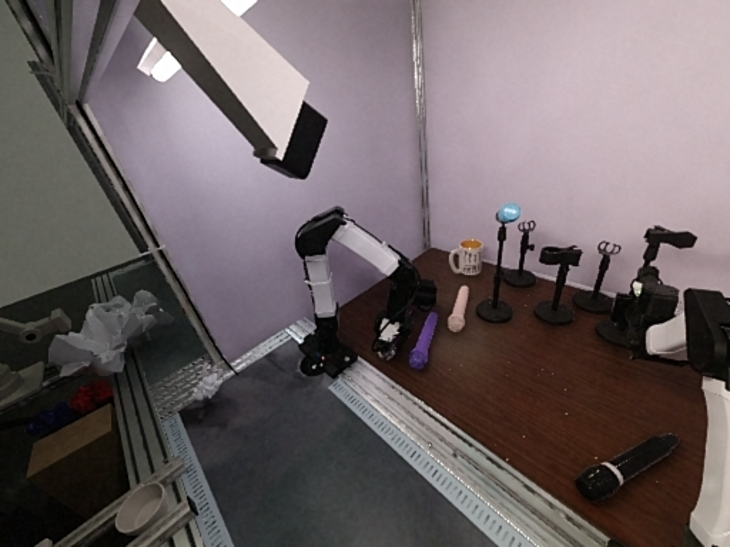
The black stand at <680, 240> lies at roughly 25.5 in from the camera.
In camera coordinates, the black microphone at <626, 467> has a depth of 21.0 in.
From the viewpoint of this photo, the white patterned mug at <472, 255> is 44.7 in away.
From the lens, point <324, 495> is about 23.6 in away.
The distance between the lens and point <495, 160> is 42.7 in.
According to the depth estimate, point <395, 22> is 40.0 in from the camera.
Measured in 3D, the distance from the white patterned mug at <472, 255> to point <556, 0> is 29.4 in.
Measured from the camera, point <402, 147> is 47.6 in away.
